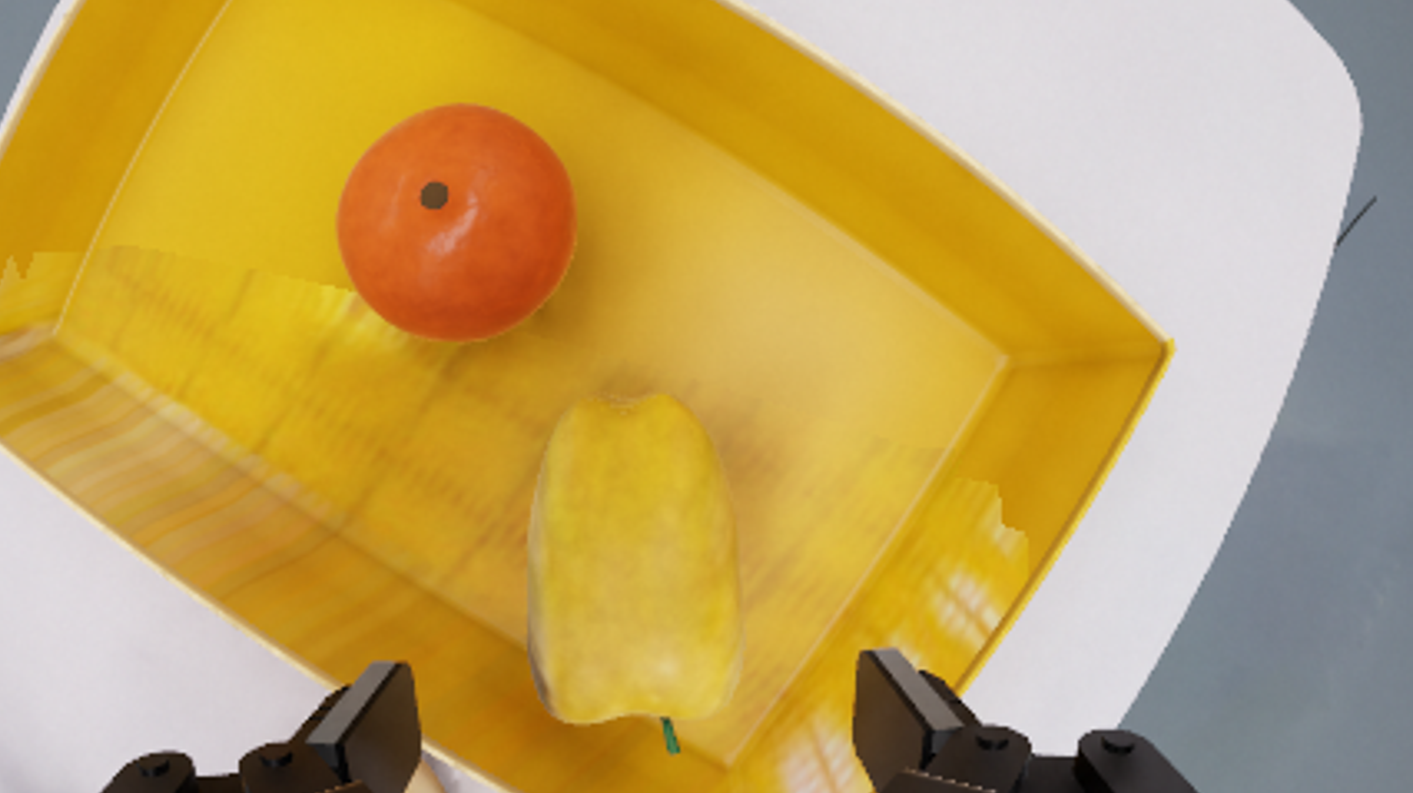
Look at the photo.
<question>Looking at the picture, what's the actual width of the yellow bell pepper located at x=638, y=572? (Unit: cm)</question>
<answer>Roughly 6.0 cm.</answer>
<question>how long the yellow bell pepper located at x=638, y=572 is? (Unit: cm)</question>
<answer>Maybe 9.1 cm.</answer>
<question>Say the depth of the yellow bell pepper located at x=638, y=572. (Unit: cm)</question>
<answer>Roughly 21.0 cm.</answer>
